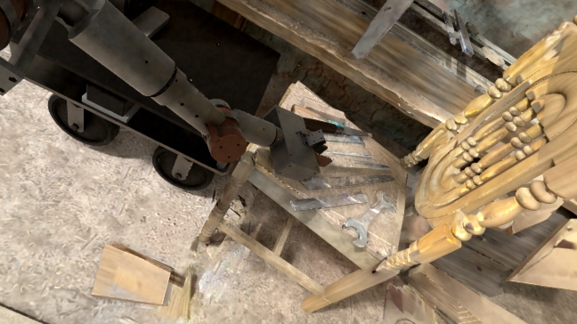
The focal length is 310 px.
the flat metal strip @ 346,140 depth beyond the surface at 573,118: 36 cm
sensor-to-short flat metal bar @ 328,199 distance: 69 cm
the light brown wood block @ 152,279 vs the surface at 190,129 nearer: The surface at 190,129
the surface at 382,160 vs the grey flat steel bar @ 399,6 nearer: The grey flat steel bar @ 399,6
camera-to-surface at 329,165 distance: 73 cm
